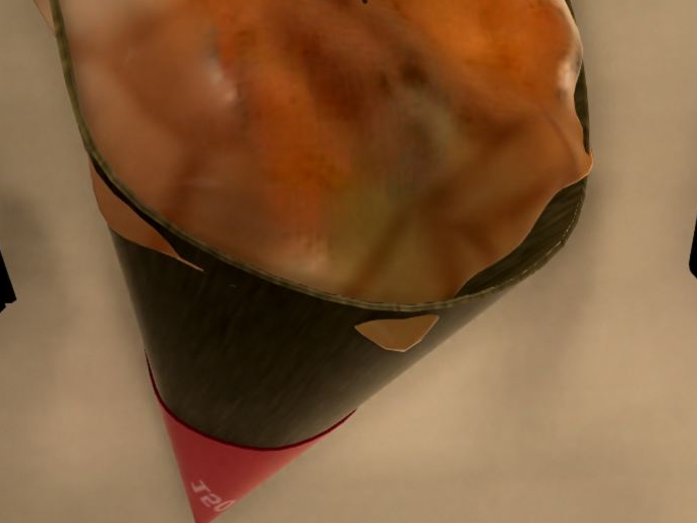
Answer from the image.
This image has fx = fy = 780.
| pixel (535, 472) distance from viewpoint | 143 mm |
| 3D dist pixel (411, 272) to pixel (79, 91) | 33 mm |
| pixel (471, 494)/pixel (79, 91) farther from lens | pixel (471, 494) |
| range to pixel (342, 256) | 68 mm |
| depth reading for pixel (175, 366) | 86 mm |
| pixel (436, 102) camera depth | 77 mm |
